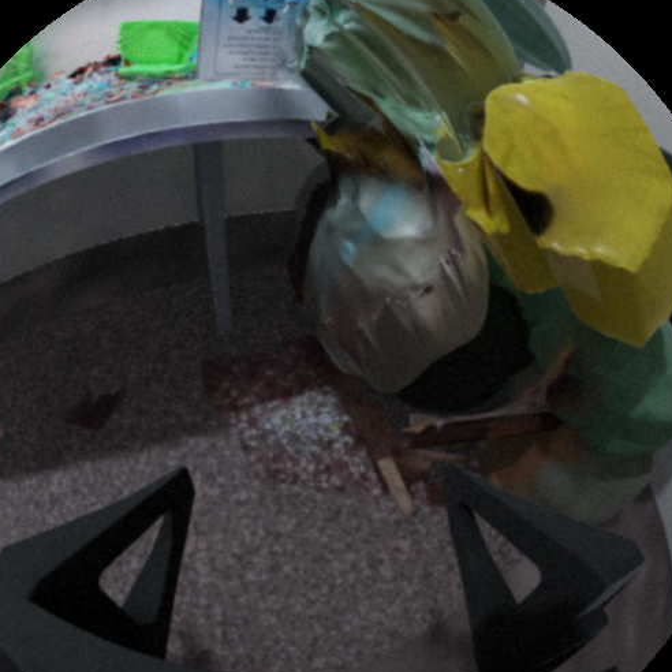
**Question:** Tell me: the yellow plastic bag at (534, 187) or the green bag at (426, 130), which is nearer the camera?
**Answer:** Comparing the yellow plastic bag at (534, 187) with the green bag at (426, 130), the nearer to the camera is the yellow plastic bag.

**Question:** What's the range from the camera to the grey plastic bag at (399, 247)? I need it in cm.
**Answer:** The camera sees the grey plastic bag at (399, 247) at a depth of 39.0 cm.

**Question:** How much distance separates the camera from the green sack at (407, 43)? I need it in cm.
**Answer:** The distance from the camera to the green sack at (407, 43) comes out to 24.4 cm.

**Question:** How much distance lies between the grey plastic bag at (399, 247) and the yellow plastic bag at (534, 187), point to point? I need it in cm.
**Answer:** A string stretched from the grey plastic bag at (399, 247) to the yellow plastic bag at (534, 187) would measure 19.6 cm.

**Question:** Is the gap between the camera and pixel (485, 153) smaller than 50 cm? Reply YES or NO.
**Answer:** YES

**Question:** How much further away from here is pixel (616, 328) than pixel (593, 202)? I need it in cm.
**Answer:** How much farther pixel (616, 328) is than pixel (593, 202) from the camera: 4.7 cm.

